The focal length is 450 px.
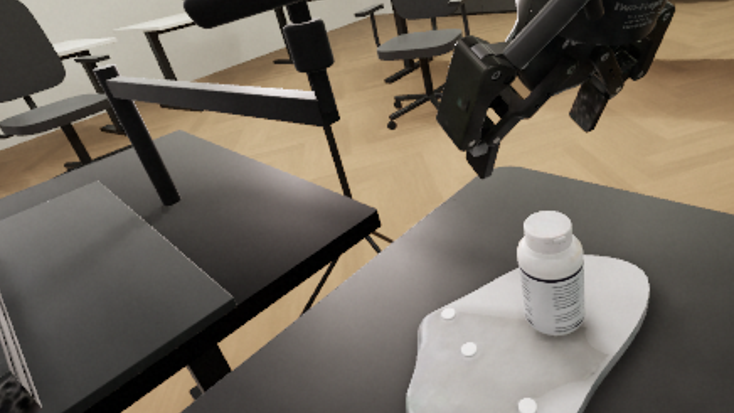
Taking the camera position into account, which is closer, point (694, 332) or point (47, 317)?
point (694, 332)

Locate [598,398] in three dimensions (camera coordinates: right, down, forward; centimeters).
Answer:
(18.4, 14.9, 34.4)

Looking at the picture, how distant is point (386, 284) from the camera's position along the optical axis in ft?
1.731

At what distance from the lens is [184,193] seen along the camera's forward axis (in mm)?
859

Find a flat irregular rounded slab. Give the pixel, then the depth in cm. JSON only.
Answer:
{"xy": [515, 391], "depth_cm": 35.8}

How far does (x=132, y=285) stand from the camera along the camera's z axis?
623 mm

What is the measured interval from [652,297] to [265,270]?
436mm

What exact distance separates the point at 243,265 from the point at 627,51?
0.505 m

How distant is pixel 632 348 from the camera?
0.367m

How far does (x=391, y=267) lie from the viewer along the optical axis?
0.550 meters

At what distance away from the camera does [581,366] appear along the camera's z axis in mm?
356

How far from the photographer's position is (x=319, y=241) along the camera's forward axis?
618mm

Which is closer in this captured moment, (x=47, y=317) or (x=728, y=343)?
(x=728, y=343)

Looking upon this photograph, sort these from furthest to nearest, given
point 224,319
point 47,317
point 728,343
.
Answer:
1. point 47,317
2. point 224,319
3. point 728,343

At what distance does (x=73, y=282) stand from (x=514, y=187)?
1.908 feet

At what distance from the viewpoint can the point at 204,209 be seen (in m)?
0.782

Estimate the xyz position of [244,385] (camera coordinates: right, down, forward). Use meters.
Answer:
(-0.103, 0.159, 0.470)

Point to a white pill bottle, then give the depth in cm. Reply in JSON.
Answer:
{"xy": [554, 316], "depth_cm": 37.1}

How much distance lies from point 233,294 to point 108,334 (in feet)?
0.394
